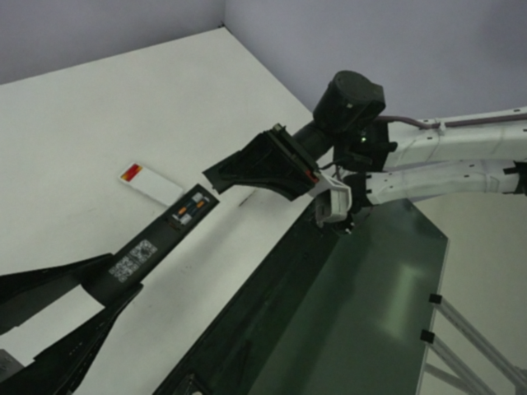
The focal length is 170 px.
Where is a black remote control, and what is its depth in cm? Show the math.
Location: (146, 255)
Endpoints: (140, 232), (163, 258)
Size in pixels = √((163 − 140)² + (258 − 232)²) = 35 px
Real size ≈ 4.0 cm
Depth = focal length × real size ÷ size in pixels = 170 × 4.0 ÷ 35 = 19.4 cm
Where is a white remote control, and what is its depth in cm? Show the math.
Location: (172, 191)
Endpoints: (145, 194), (156, 173)
Size in pixels = √((156 − 145)² + (194 − 173)²) = 24 px
Real size ≈ 5.4 cm
Depth = focal length × real size ÷ size in pixels = 170 × 5.4 ÷ 24 = 38.3 cm
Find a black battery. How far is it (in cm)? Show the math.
Location: (188, 215)
Endpoints: (181, 223), (207, 198)
Size in pixels = √((207 − 181)² + (223 − 198)²) = 36 px
Real size ≈ 4.3 cm
Depth = focal length × real size ÷ size in pixels = 170 × 4.3 ÷ 36 = 20.3 cm
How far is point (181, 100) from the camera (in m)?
0.498
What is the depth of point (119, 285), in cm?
16.6
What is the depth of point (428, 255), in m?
0.605
